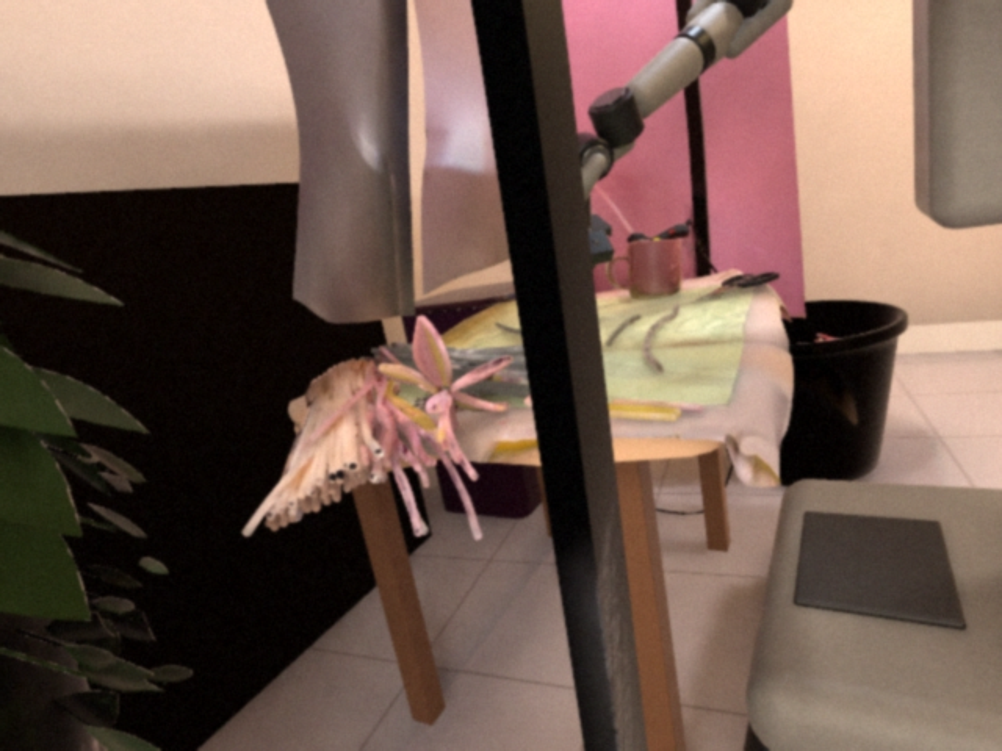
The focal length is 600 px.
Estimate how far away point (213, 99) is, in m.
1.206
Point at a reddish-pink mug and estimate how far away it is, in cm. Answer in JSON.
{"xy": [647, 271], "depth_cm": 97.4}
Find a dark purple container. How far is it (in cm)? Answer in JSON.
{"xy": [437, 304], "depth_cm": 127.6}
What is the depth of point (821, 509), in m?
0.814
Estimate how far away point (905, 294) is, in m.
1.923
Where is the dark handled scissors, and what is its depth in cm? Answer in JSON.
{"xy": [746, 280], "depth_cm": 94.1}
